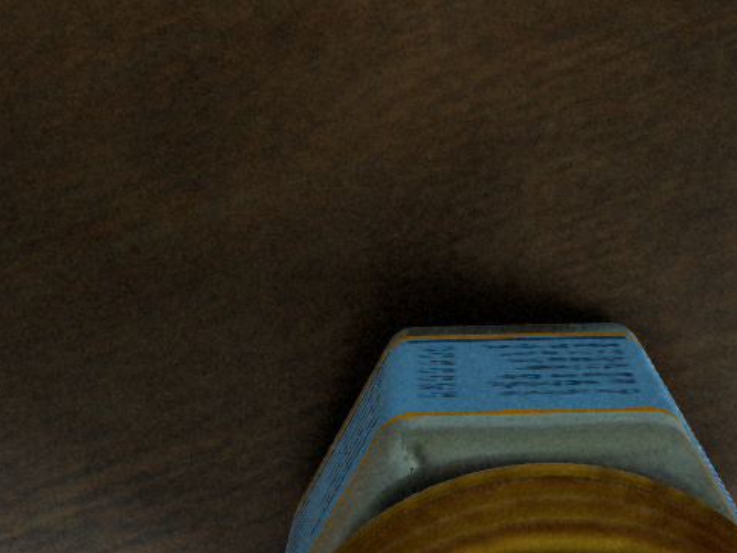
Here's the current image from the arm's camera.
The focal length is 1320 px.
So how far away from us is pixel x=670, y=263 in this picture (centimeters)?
Depth: 12.7 cm.
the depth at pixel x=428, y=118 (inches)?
4.9 in.
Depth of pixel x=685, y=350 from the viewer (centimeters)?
Depth: 12.9 cm.
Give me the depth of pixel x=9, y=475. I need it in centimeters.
Estimated at 13.5 cm.
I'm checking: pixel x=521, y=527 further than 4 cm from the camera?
Yes.
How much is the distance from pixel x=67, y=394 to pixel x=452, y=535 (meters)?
The distance is about 0.060 m.
